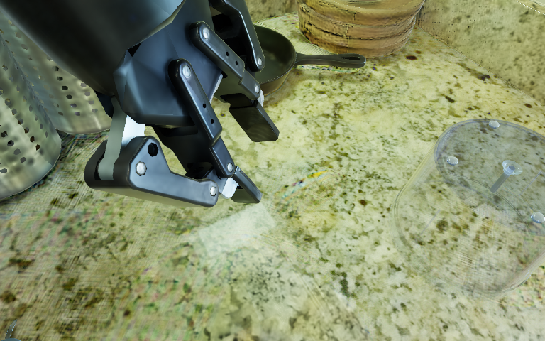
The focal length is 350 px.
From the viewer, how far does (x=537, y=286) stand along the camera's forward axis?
322 millimetres

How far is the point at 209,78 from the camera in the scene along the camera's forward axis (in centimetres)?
18.2

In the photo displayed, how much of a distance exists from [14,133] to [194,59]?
0.259m

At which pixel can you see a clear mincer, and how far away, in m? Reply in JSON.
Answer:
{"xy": [492, 232], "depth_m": 0.256}

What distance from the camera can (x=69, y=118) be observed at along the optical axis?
40.1cm

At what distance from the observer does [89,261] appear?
32.2cm

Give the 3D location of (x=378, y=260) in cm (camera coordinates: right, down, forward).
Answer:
(10.0, 8.5, 33.4)

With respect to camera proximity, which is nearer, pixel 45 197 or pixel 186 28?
pixel 186 28

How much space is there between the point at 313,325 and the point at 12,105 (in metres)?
0.329

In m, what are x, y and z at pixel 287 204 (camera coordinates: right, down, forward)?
(0.015, 0.035, 0.371)

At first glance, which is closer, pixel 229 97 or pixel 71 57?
pixel 71 57

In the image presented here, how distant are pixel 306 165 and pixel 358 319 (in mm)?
173

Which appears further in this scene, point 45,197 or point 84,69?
point 45,197

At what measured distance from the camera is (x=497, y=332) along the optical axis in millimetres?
295

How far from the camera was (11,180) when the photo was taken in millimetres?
349

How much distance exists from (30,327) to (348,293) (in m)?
0.264

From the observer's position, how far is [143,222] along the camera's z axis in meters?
0.351

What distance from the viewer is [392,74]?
52.9cm
